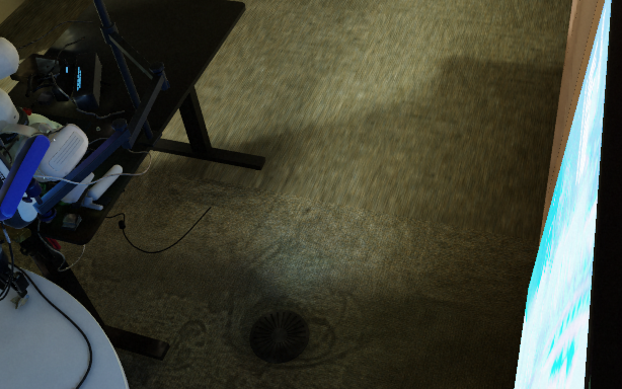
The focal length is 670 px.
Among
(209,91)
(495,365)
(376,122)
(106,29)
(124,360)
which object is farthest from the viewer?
(209,91)

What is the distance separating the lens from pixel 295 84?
3.46 meters

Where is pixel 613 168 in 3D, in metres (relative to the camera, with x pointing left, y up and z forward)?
(-0.259, 0.022, 0.574)

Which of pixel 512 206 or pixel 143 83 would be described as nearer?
pixel 143 83

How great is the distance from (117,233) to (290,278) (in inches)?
31.77

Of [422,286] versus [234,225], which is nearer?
[422,286]

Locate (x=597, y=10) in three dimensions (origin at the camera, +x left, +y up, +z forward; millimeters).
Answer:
(-847, 544, 1984)

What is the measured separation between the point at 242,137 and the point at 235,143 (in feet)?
0.16

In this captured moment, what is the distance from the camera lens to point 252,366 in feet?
7.95

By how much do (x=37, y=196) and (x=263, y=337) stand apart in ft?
4.52

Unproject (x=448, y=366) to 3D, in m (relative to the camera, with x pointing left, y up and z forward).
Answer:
(-0.481, -0.602, 2.351)

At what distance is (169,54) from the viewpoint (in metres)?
2.34

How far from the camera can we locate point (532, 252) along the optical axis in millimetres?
2633

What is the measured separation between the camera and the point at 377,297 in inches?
100.98

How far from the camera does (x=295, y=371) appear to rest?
2.39m

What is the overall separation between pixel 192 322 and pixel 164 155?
953 millimetres

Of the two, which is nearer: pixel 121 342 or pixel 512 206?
pixel 121 342

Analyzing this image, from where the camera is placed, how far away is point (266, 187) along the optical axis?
9.827 feet

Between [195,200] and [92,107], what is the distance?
0.89 metres

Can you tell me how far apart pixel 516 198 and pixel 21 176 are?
212.8cm

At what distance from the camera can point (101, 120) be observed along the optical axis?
2.14 metres

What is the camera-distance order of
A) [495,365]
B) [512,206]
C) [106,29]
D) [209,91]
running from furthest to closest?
[209,91] → [512,206] → [495,365] → [106,29]

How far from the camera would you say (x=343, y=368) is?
2384 mm
